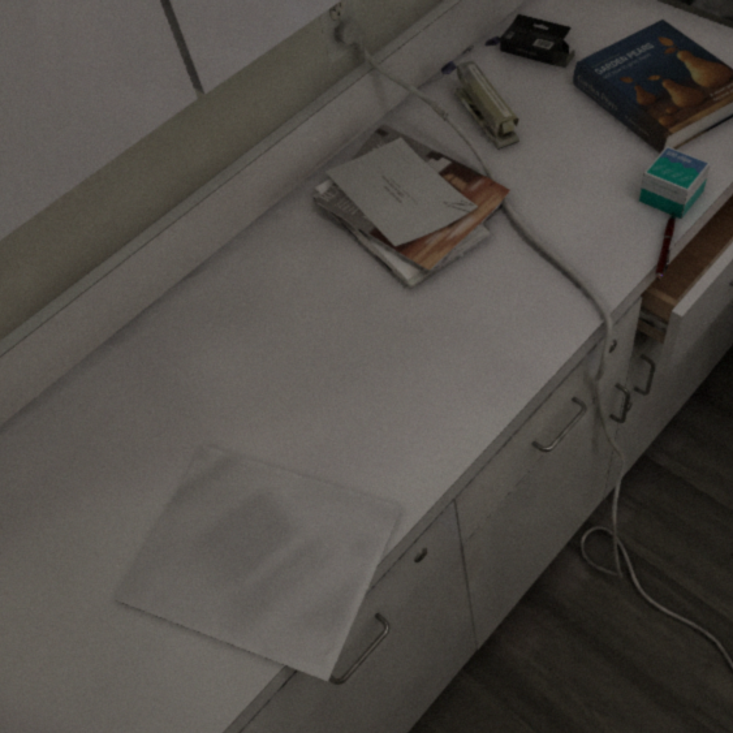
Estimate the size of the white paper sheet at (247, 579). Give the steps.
Real size ≈ 23.4 cm
Opposite edges: (224, 641), (289, 472)
Size in the image = sqrt((289 - 224)^2 + (641 - 472)^2) = 181 px
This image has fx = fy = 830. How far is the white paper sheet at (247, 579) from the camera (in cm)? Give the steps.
Distance from the camera = focal length * real size / size in the image = 830 * 23.4 / 181 = 107.3 cm
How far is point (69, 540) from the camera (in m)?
1.10
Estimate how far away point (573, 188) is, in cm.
134.9
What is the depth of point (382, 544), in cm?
105.0
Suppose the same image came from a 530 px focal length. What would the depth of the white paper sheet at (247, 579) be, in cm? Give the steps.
Distance from the camera = focal length * real size / size in the image = 530 * 23.4 / 181 = 68.5 cm
